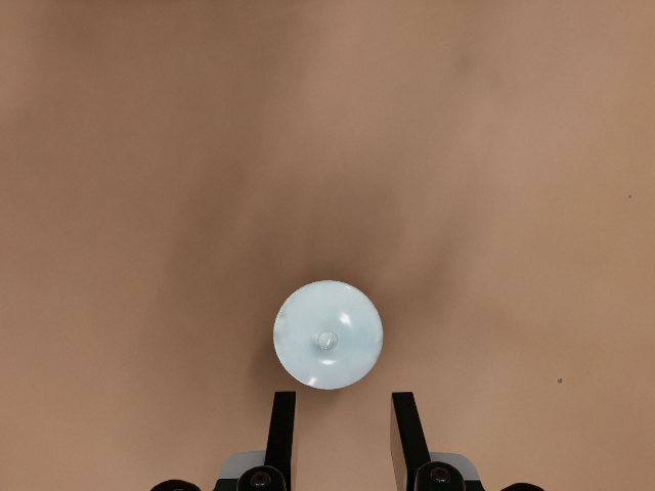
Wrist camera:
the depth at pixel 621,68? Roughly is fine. 26cm
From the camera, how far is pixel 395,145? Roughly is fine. 27cm
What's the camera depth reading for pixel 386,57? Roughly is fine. 27cm
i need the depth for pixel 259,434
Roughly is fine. 29cm
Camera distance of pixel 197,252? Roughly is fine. 28cm
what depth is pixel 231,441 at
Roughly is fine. 29cm
